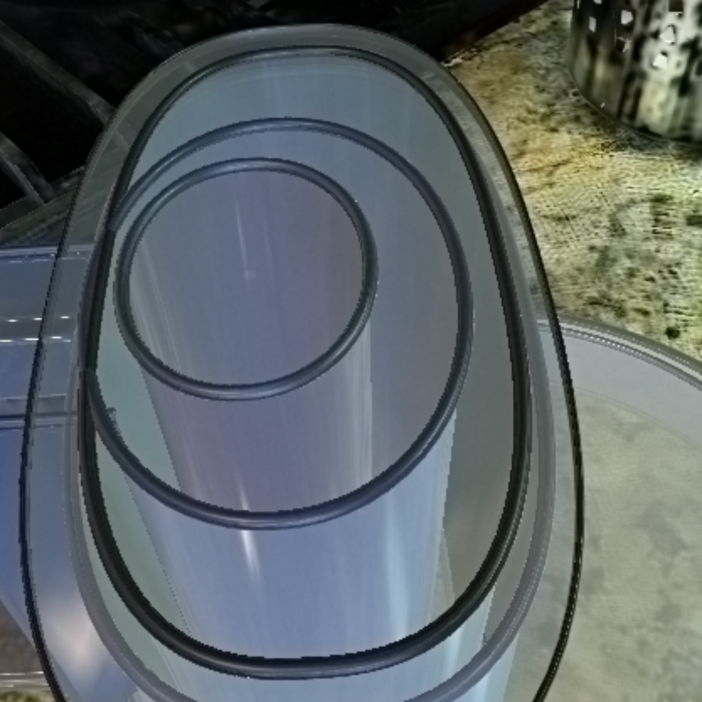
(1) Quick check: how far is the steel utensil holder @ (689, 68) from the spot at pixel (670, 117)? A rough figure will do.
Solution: Around 2 centimetres
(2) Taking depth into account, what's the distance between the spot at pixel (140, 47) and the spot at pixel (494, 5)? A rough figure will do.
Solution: Around 17 centimetres
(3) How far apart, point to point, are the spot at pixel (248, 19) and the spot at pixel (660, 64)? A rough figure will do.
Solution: Around 19 centimetres
